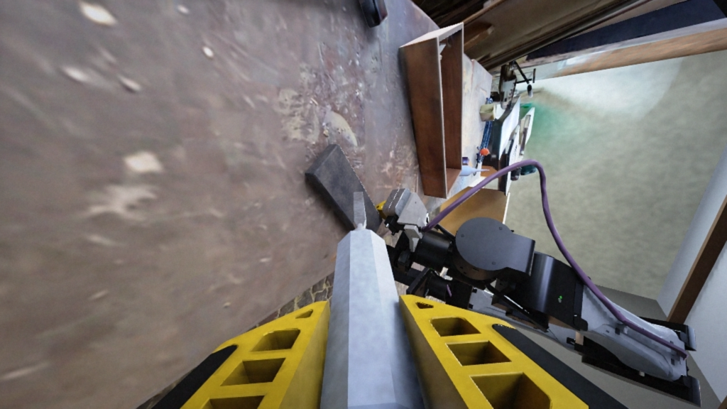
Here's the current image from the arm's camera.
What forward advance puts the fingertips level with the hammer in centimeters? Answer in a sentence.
The remaining forward travel before the fingers are even with the hammer is 29.9 cm.

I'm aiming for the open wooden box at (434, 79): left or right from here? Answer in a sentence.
Relative to the end effector, the open wooden box falls on the right.

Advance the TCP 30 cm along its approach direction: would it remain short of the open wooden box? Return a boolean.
true

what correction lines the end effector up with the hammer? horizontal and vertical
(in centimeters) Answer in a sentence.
The in-plane displacement between the gripper axis and the hammer amounts to 2.3 cm to the right and 22.7 cm up.

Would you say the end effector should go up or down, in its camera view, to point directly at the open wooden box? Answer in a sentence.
For pointing at the open wooden box, the required shift in the wrist image is up.

